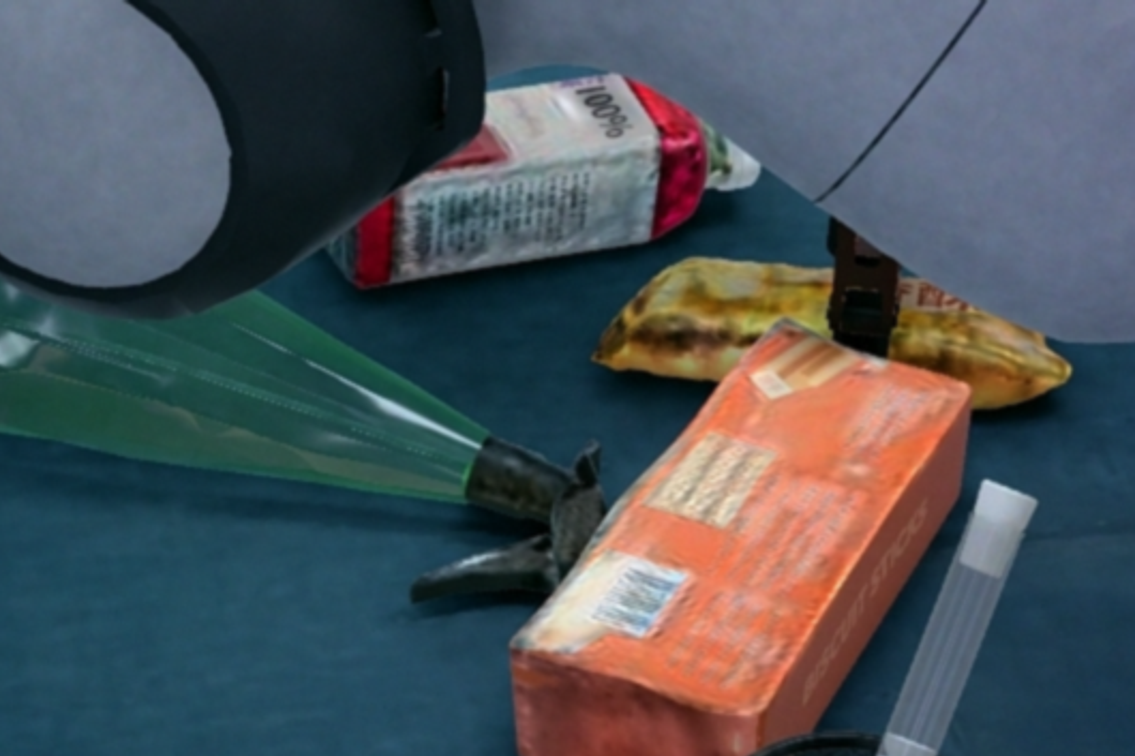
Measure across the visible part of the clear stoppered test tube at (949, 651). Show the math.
Physical size ≈ 1.8 cm
Endpoints: (921, 640), (974, 661)
Size in the image = √((974 − 921)² + (661 − 640)²) = 57 px
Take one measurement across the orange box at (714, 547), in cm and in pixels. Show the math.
Physical size ≈ 10.3 cm
Endpoints: (632, 484), (858, 657)
Size in the image = √((858 − 632)² + (657 − 484)²) = 285 px
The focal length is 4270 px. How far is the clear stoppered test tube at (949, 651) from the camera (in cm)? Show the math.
Depth = focal length × physical size ÷ size in the image = 4270 × 1.8 ÷ 57 = 134.8 cm
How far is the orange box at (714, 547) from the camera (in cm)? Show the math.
Depth = focal length × physical size ÷ size in the image = 4270 × 10.3 ÷ 285 = 154.3 cm
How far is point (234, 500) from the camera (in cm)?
161.2
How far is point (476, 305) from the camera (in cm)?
172.5
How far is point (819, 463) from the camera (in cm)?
155.9
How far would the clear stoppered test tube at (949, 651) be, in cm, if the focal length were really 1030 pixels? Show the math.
Depth = focal length × physical size ÷ size in the image = 1030 × 1.8 ÷ 57 = 32.5 cm
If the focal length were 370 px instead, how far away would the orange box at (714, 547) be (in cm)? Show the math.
Depth = focal length × physical size ÷ size in the image = 370 × 10.3 ÷ 285 = 13.4 cm
